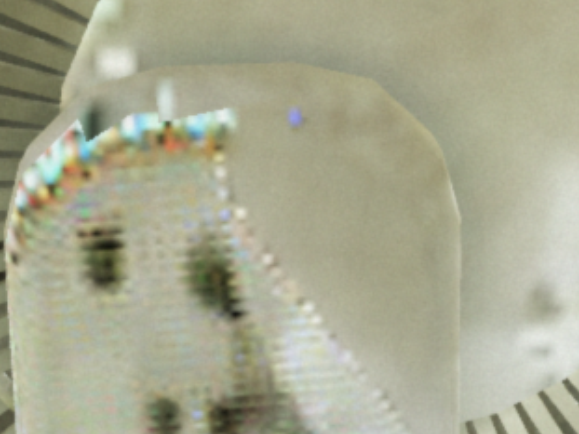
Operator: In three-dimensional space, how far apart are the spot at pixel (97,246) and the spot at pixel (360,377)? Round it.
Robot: 4cm.
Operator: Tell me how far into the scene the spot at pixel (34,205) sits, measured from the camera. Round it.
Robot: 10cm.
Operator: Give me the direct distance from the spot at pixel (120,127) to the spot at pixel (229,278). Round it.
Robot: 2cm.
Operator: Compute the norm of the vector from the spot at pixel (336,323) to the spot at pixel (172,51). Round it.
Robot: 4cm.
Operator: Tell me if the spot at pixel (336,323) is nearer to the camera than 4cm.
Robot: No.
